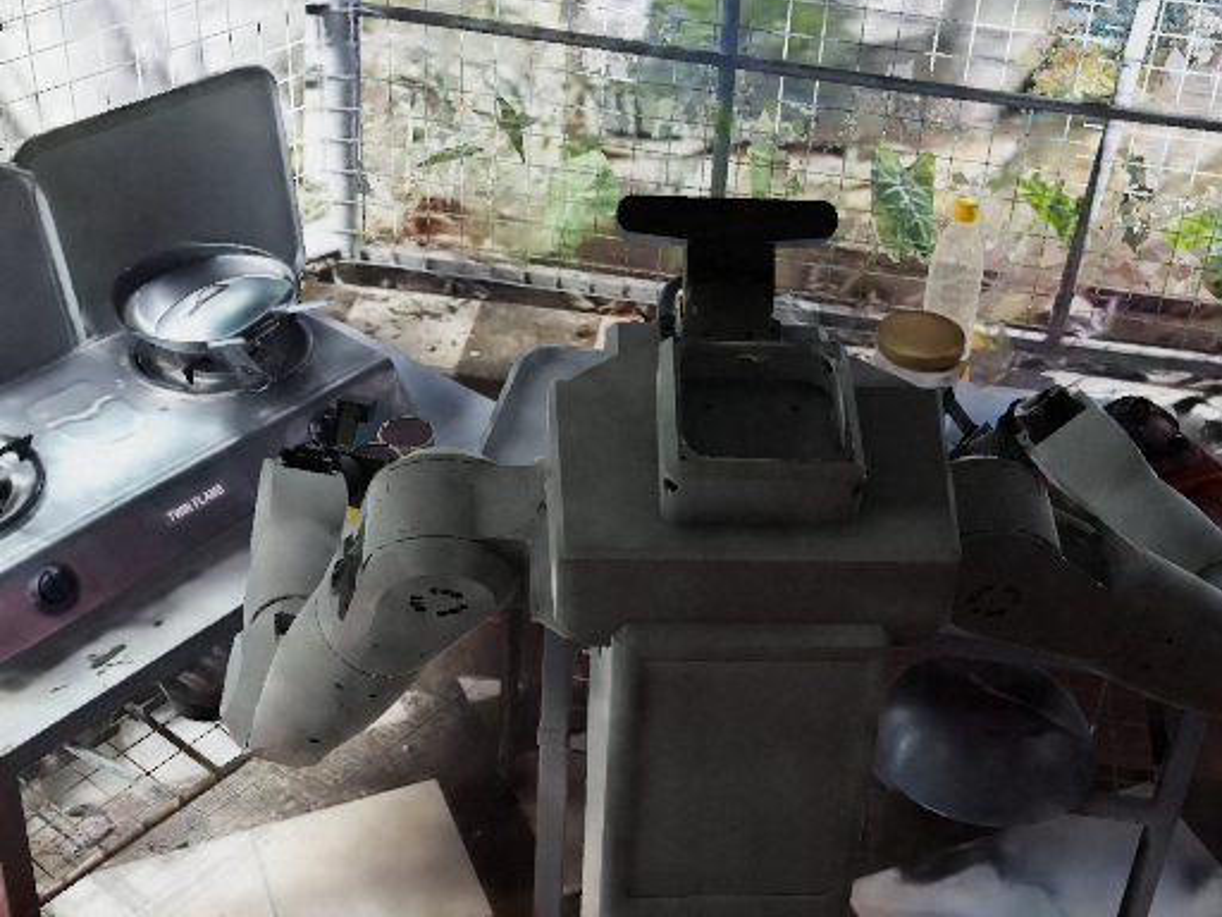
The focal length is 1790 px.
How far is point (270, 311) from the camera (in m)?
2.391
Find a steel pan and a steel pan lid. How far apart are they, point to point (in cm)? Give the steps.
Steel pan: at (158, 287), depth ≈ 248.4 cm
Steel pan lid: at (206, 306), depth ≈ 239.9 cm
Offset in the image plane ≈ 9.7 cm
Depth offset = 248.4 − 239.9 = 8.5 cm
Total distance = √(offset in the image plane² + depth offset²) = √(9.7² + 8.5²) = 12.9 cm
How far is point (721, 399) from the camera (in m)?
1.217
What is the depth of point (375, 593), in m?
1.357
